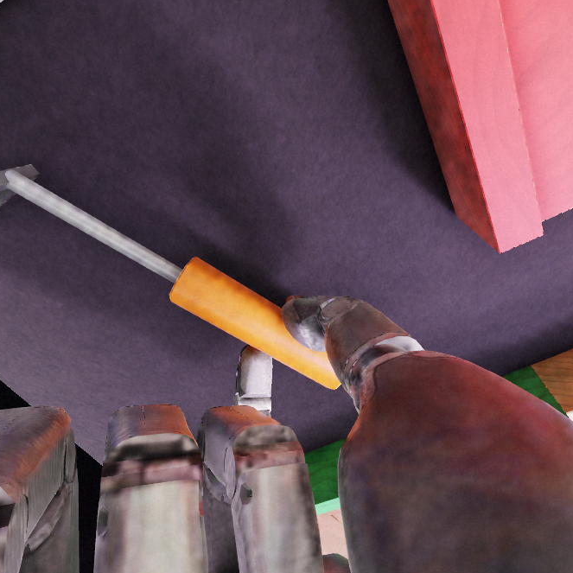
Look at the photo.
Along the viewing direction, how far away is pixel (317, 359)?
132 millimetres
Pixel (254, 428) and pixel (79, 111): how much farther off is the second one?
78 millimetres
Which lies at a shorter distance from the camera: pixel (292, 441) or pixel (269, 189)?
Pixel (292, 441)
What's the depth to pixel (189, 44)?
128 millimetres
Please report the distance between the lens and pixel (387, 248).
145 millimetres
Can you estimate how far pixel (79, 111) is from pixel (317, 359)?
130 millimetres
From pixel (292, 441), how far is pixel (254, 428)?
9 millimetres
